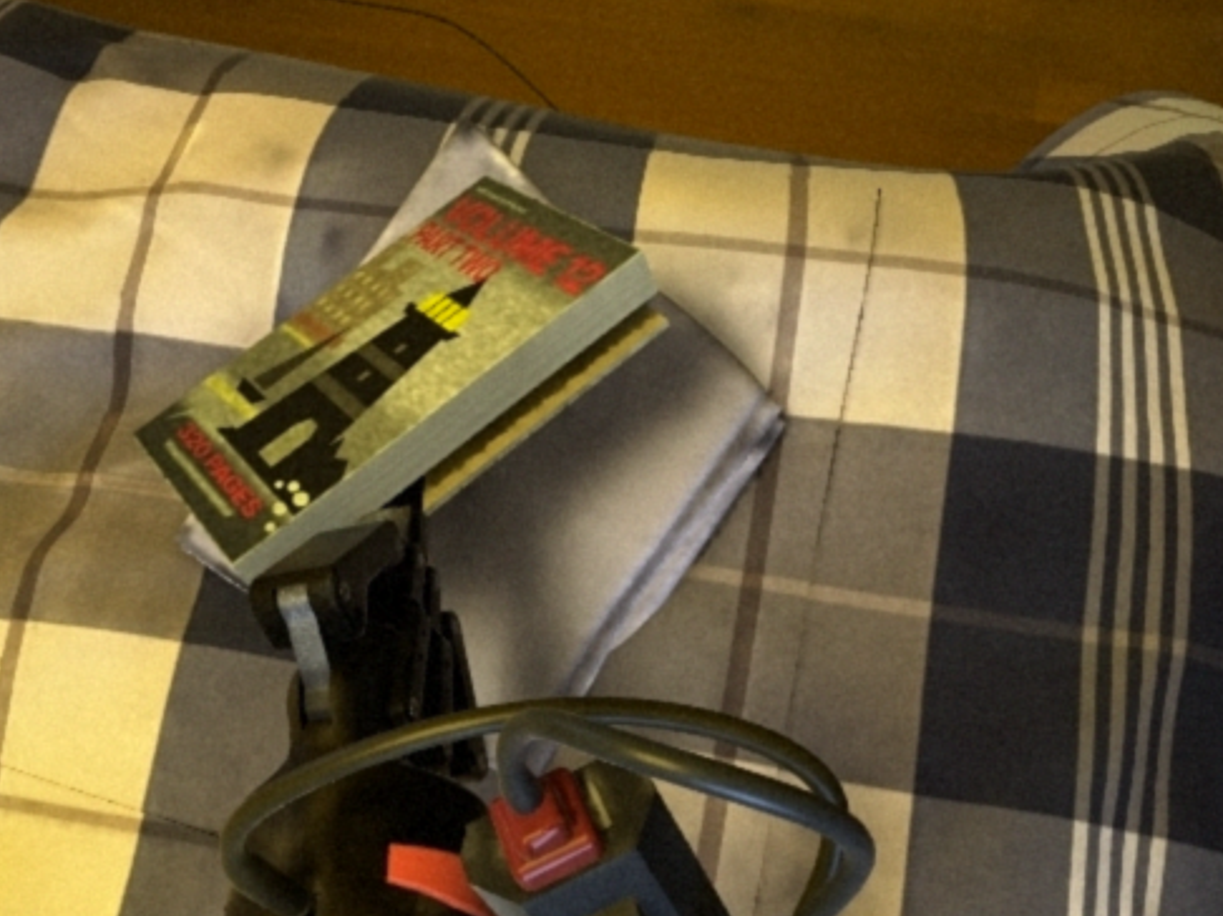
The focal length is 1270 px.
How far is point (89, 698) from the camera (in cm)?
55.5
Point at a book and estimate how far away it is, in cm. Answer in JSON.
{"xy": [424, 323], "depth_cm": 44.7}
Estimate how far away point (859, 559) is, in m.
0.544
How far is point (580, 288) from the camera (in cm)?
42.5
